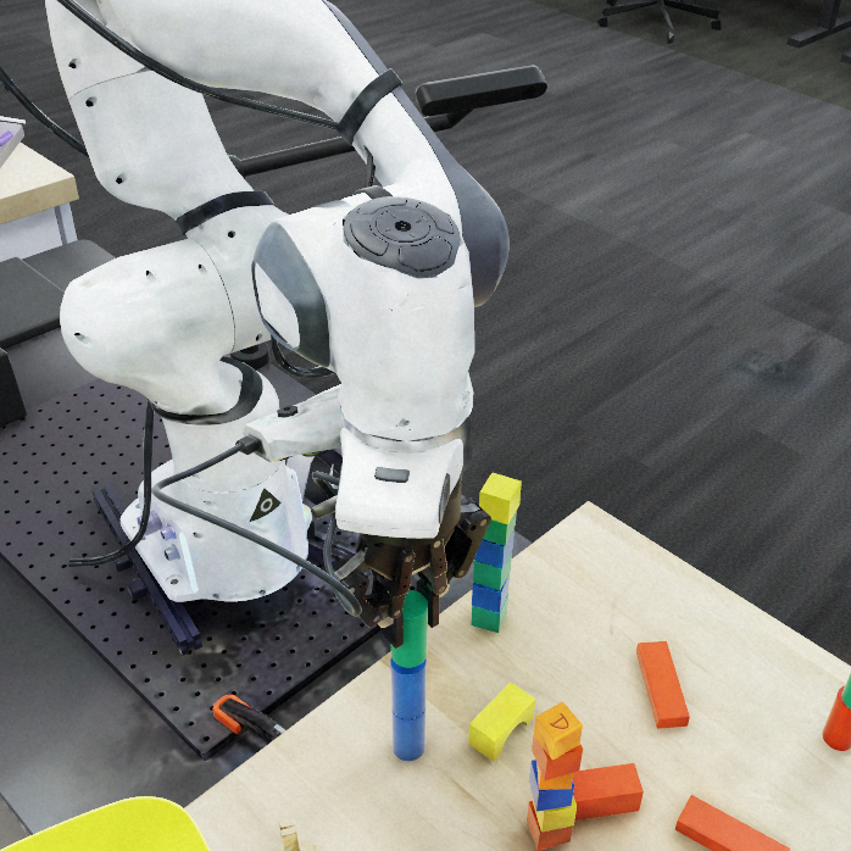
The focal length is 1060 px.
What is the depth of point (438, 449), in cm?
67.9
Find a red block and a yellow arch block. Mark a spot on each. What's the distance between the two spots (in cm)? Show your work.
Red block: at (666, 690), depth ~ 99.2 cm
Yellow arch block: at (482, 737), depth ~ 92.7 cm
Offset across the image ~ 17.2 cm
Depth offset = 99.2 - 92.7 = 6.5 cm
Total distance = sqrt(offset across the image**2 + depth offset**2) = sqrt(17.2**2 + 6.5**2) = 18.4 cm
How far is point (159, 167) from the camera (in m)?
0.901
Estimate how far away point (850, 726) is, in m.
0.946
